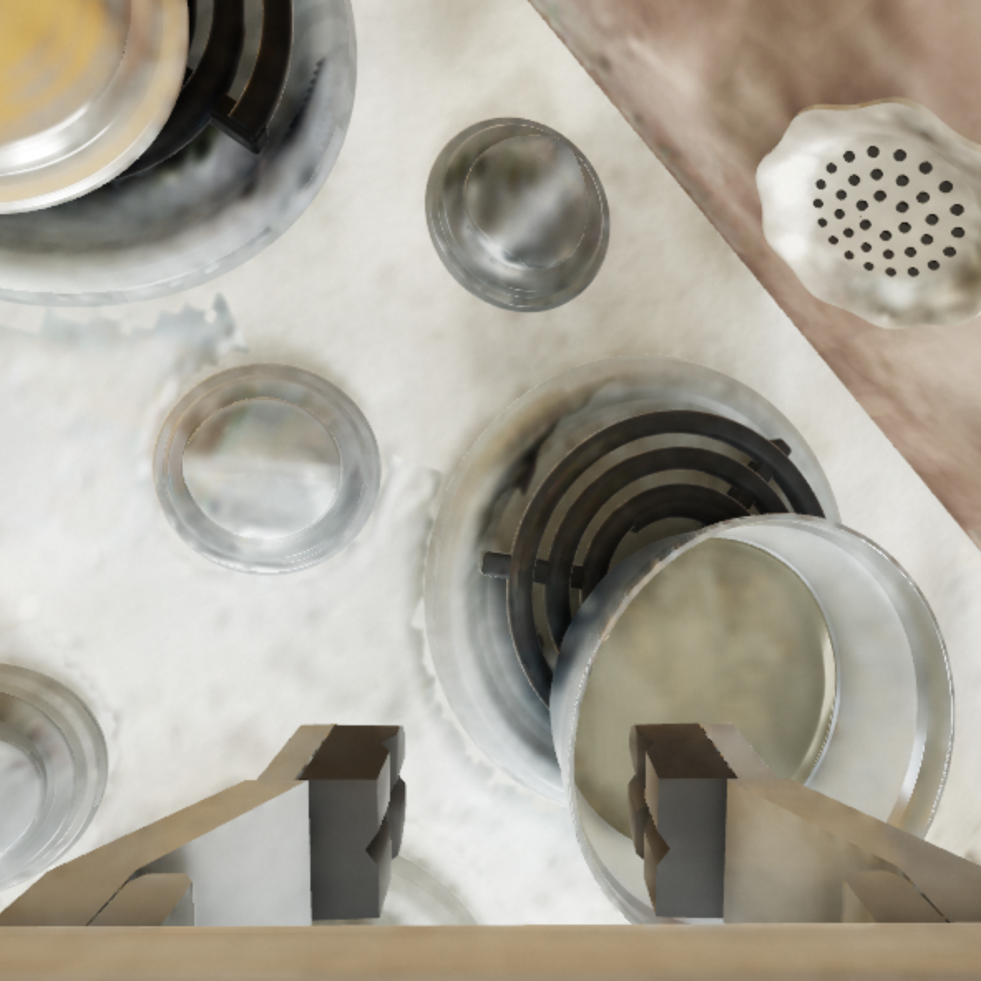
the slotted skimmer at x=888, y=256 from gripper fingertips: 12.0 centimeters
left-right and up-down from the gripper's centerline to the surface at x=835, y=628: right: 8.6 centimeters, up: 0.1 centimeters
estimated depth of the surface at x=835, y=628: 15.4 centimeters
